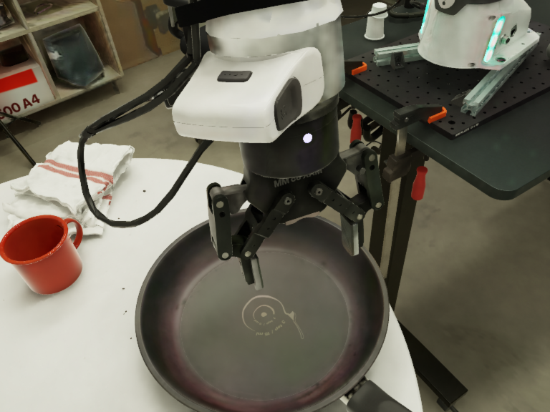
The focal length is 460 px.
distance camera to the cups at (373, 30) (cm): 100.3
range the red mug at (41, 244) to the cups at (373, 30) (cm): 77.9
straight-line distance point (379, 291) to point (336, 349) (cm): 9.0
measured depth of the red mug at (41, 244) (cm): 69.9
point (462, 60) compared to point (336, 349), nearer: point (336, 349)
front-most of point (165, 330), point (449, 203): point (165, 330)
